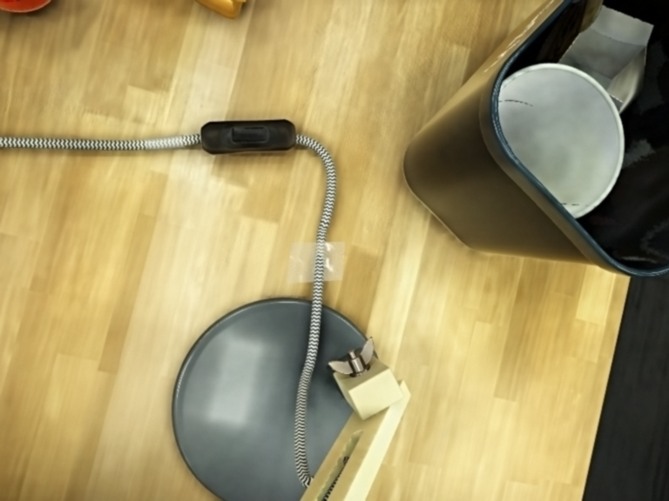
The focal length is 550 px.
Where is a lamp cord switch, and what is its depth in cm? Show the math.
Position in the image: (240, 139)
Edges: (201, 139), (296, 134)
Size in the image = √((296 - 201)² + (139 - 134)²) = 95 px
True size ≈ 6.3 cm
Distance = focal length × true size / size in the image = 550 × 6.3 / 95 = 36.5 cm
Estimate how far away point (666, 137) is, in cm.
34.4
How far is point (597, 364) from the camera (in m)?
0.432
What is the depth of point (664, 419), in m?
1.268
